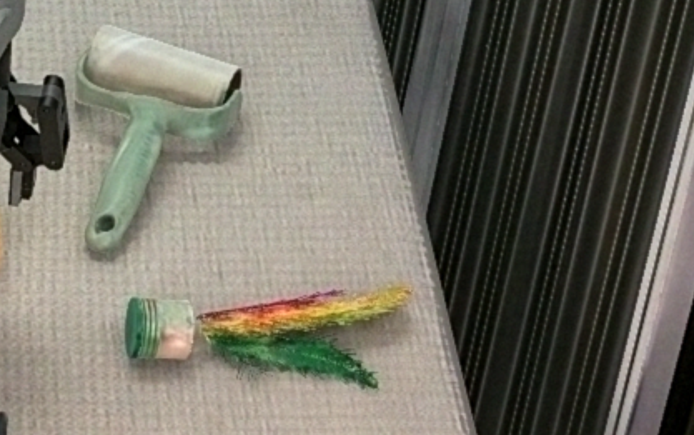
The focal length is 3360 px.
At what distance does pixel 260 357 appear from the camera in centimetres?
205.1

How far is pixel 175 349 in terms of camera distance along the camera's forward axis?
6.660ft

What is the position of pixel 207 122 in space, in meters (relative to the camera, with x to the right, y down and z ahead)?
(-0.091, -0.062, 2.198)

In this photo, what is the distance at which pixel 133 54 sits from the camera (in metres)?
2.222

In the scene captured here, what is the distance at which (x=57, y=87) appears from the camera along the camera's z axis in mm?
1951

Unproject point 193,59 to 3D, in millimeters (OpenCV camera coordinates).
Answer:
(-101, -105, 2222)

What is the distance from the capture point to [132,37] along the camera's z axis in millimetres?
2231

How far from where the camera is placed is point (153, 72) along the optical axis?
2.218m

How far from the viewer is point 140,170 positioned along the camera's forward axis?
2.140m

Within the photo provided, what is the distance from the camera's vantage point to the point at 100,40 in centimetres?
222.7
